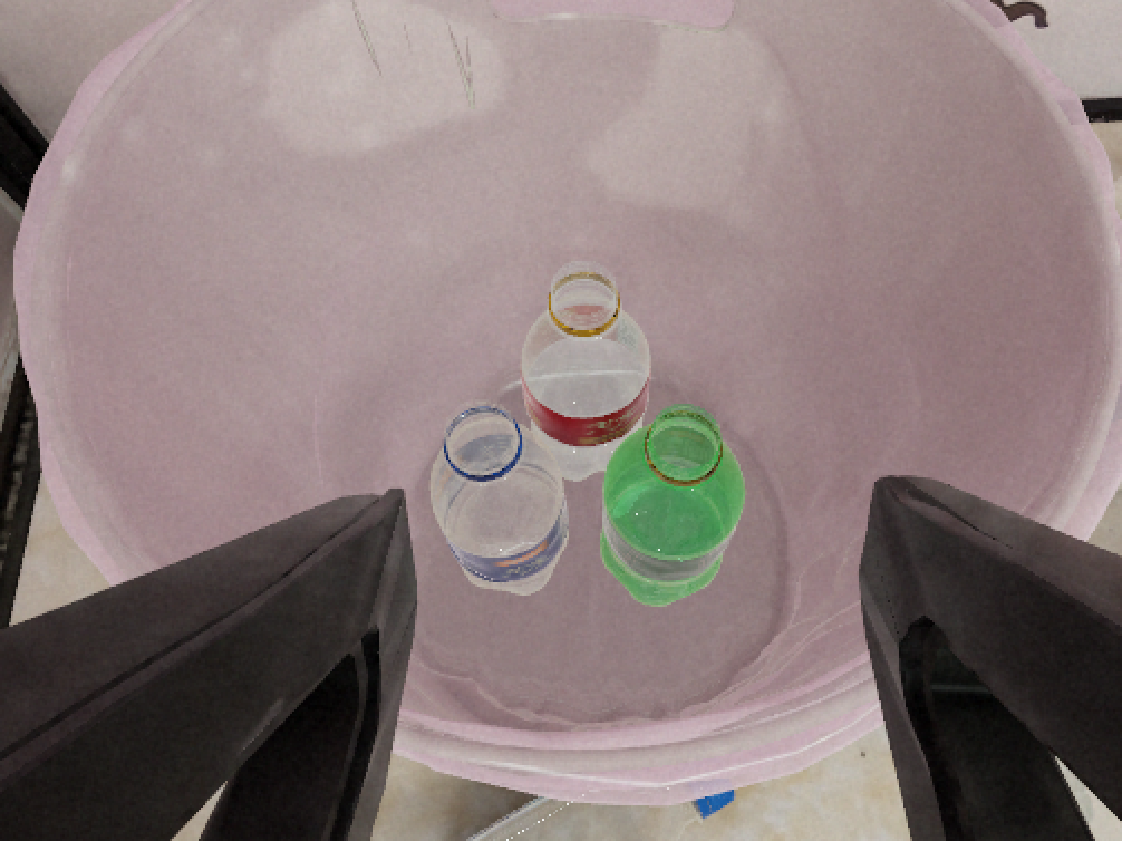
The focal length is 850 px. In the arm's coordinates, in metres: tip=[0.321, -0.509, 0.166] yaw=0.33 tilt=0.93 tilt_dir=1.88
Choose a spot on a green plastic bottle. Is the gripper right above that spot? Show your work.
Green plastic bottle: at (663, 556)
Going straight down, the gripper lands at: (611, 736)
Error right in the image ≈ 0.022 m
Error up in the image ≈ 0.073 m
Image right, in the arm's axes = (cos(yaw), sin(yaw)) = (cos(0.33), sin(0.33)) = (0.946, 0.324)
Image up, in the arm's axes = (-sin(yaw), cos(yaw)) = (-0.324, 0.946)
Move = error right · image right + error up · image up = 0.022 · (0.946, 0.324) + 0.073 · (-0.324, 0.946) = (-0.003, 0.076) m
Target = tip + move = (0.321, -0.509) + (-0.003, 0.076) = (0.318, -0.433) m
Distance to move = √((-0.003)² + 0.076²) = 0.076 m
Lined up (within 0.02 m)? 0.076 ≥ 0.02, so no
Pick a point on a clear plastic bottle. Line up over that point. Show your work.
Clear plastic bottle: at (503, 478)
Going straight down, the gripper lands at: (611, 736)
Error right in the image ≈ -0.041 m
Error up in the image ≈ 0.092 m
Image right, in the arm's axes = (cos(yaw), sin(yaw)) = (cos(0.33), sin(0.33)) = (0.946, 0.324)
Image up, in the arm's axes = (-sin(yaw), cos(yaw)) = (-0.324, 0.946)
Move = error right · image right + error up · image up = -0.041 · (0.946, 0.324) + 0.092 · (-0.324, 0.946) = (-0.069, 0.074) m
Target = tip + move = (0.321, -0.509) + (-0.069, 0.074) = (0.252, -0.435) m
Distance to move = √((-0.069)² + 0.074²) = 0.101 m
Lined up to begin with (within 0.02 m)? 0.101 ≥ 0.02, so no
